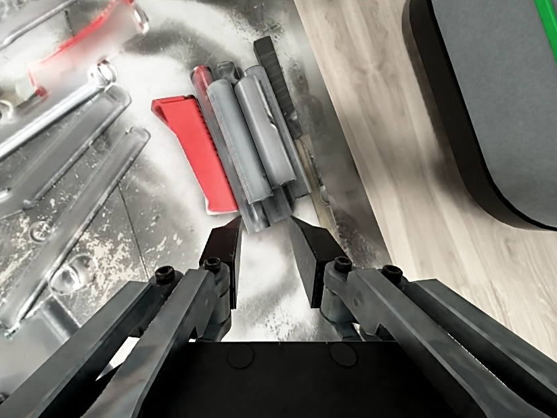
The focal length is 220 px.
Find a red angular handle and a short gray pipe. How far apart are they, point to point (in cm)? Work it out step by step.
Red angular handle: at (218, 196), depth ≈ 19.2 cm
Short gray pipe: at (283, 166), depth ≈ 17.3 cm
Difference in the image plane ≈ 5.9 cm
Depth difference = 19.2 - 17.3 = 1.9 cm
Total distance = sqrt(difference in the image plane^2 + depth difference^2) = sqrt(5.9^2 + 1.9^2) = 6.2 cm
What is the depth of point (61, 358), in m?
0.033
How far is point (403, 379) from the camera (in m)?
0.037
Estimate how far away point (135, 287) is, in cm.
4.8
